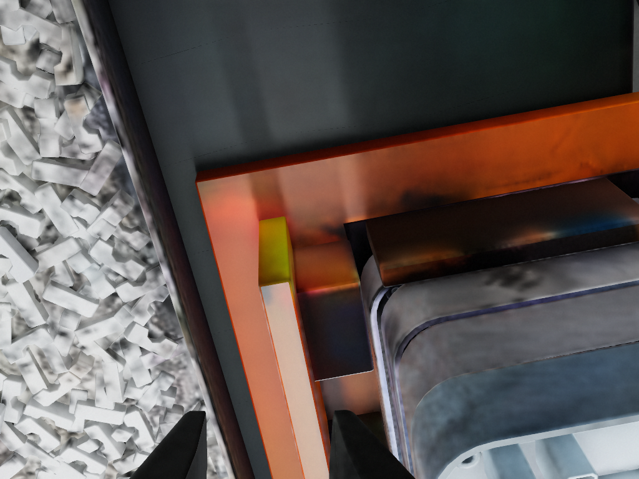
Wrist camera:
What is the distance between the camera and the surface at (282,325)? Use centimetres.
Estimated at 19.7 centimetres.
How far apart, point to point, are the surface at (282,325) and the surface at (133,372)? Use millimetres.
My estimate is 71 millimetres.
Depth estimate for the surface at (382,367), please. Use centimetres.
Around 22.7 centimetres.
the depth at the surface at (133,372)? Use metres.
Its depth is about 0.239 metres.
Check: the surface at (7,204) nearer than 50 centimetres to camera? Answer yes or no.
yes
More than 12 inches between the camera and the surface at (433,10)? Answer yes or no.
no
